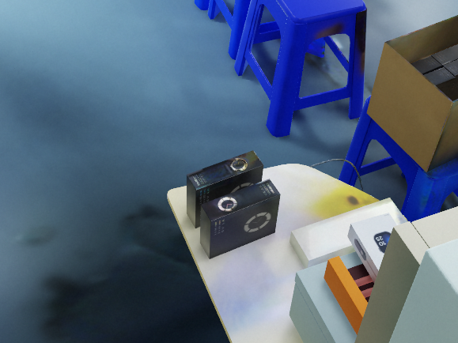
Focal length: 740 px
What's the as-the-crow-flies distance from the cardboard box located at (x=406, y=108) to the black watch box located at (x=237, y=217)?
Roughly 0.58 metres.
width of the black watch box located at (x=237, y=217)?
Roughly 0.17 metres.
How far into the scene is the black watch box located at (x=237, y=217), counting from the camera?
Roughly 1.43 metres.
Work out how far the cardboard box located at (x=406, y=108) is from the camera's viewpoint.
Roughly 1.77 metres.
